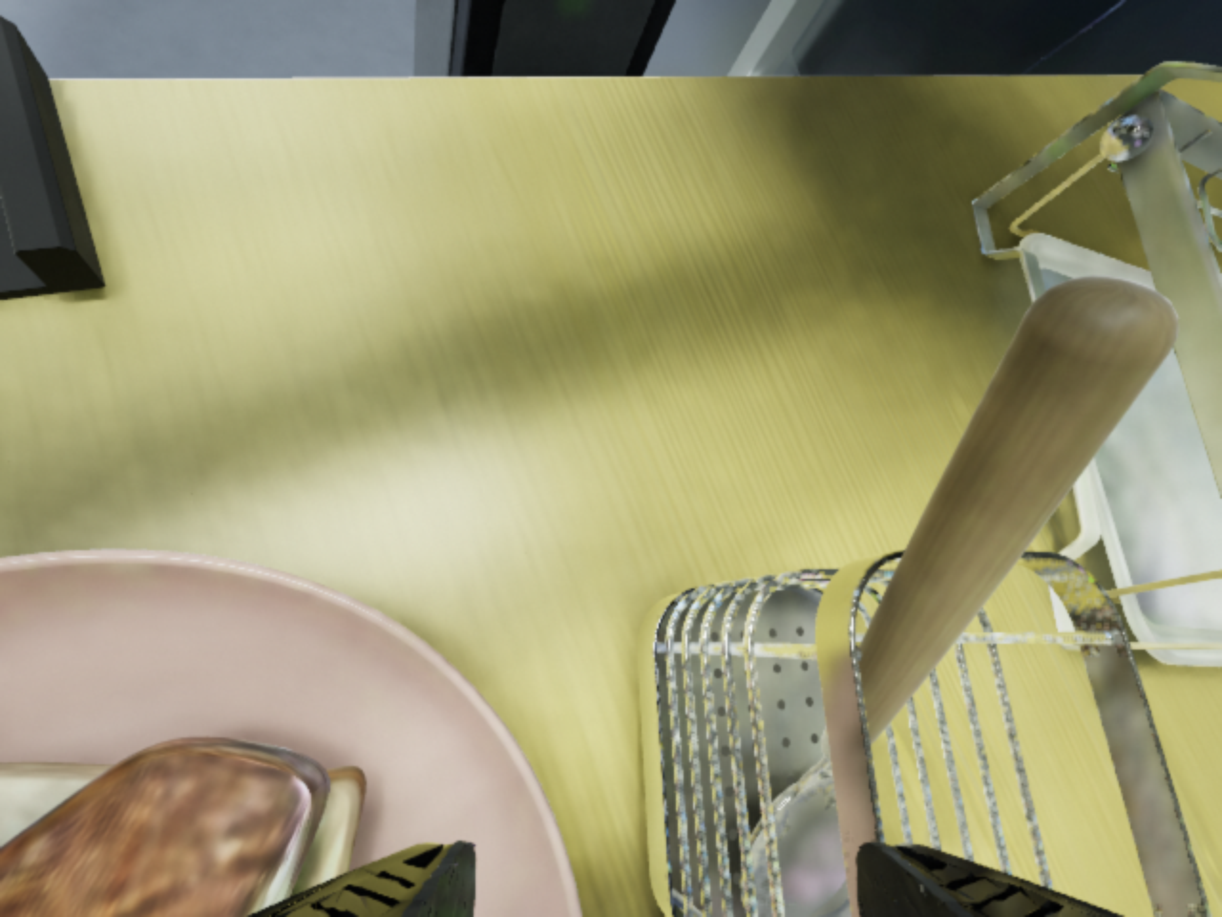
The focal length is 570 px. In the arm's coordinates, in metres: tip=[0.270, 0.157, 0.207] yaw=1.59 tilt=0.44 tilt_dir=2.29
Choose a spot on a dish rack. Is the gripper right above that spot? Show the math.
Dish rack: pixel (1137, 149)
Spot straight below the gripper: (499, 725)
Gap right in the image ~ 0.263 m
Gap up in the image ~ 0.237 m
Image right, in the arm's axes = (cos(yaw), sin(yaw)) = (cos(1.59), sin(1.59)) = (-0.019, 1.000)
Image up, in the arm's axes = (-sin(yaw), cos(yaw)) = (-1.000, -0.019)
Move = gap right * image right + gap up * image up = 0.263 * (-0.019, 1.000) + 0.237 * (-1.000, -0.019) = (-0.242, 0.258) m
Goal = tip + move = (0.270, 0.157) + (-0.242, 0.258) = (0.028, 0.415) m
Distance to move = sqrt((-0.242)**2 + 0.258**2) = 0.354 m
Lined up (within 0.02 m)? 0.354 >= 0.02, so no
